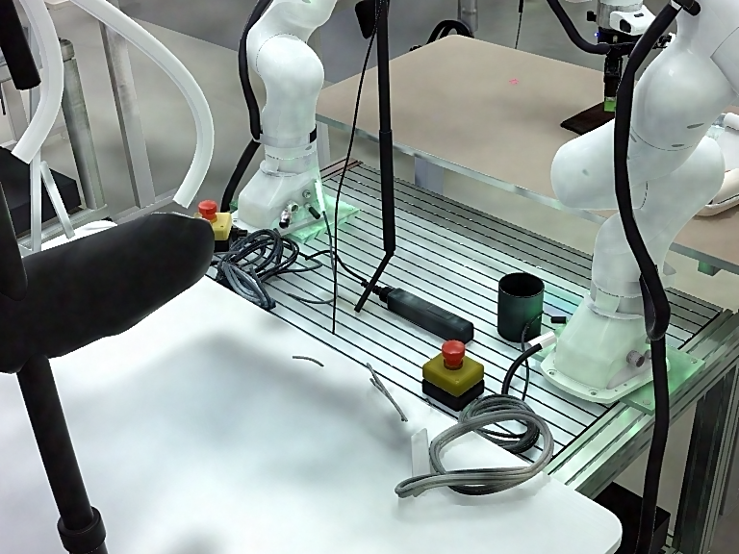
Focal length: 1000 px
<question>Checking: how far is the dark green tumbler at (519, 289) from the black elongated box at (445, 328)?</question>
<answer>0.15 m</answer>
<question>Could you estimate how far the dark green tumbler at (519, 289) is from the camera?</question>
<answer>1.78 m</answer>
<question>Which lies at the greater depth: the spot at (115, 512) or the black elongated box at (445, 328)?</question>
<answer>the black elongated box at (445, 328)</answer>
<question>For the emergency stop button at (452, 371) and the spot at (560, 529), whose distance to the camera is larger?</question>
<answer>the emergency stop button at (452, 371)</answer>
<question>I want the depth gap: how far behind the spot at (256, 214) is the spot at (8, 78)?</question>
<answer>0.99 m</answer>
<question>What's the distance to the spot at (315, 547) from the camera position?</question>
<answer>1.25 m</answer>
